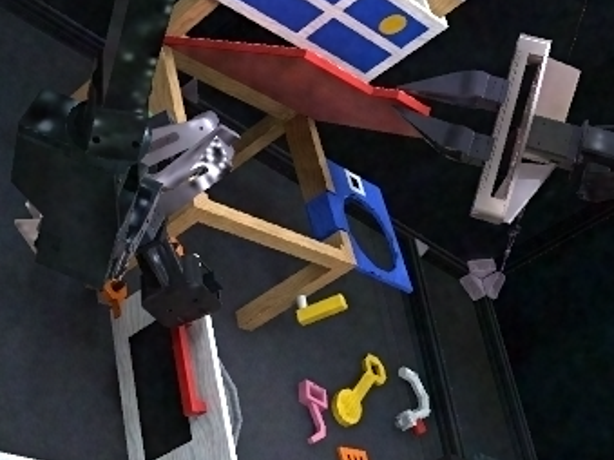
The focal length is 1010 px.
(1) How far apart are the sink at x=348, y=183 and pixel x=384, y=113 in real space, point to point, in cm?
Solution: Roughly 17.8 centimeters.
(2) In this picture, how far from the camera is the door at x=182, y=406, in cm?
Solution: Looks like 76.2 centimeters.
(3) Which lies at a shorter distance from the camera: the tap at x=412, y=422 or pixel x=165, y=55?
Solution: Pixel x=165, y=55 is closest.
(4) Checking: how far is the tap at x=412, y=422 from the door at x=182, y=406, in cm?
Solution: Roughly 42.7 centimeters.
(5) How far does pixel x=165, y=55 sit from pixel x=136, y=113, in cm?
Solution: Around 38.8 centimeters, point to point.
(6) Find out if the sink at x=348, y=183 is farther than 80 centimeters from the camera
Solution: Yep
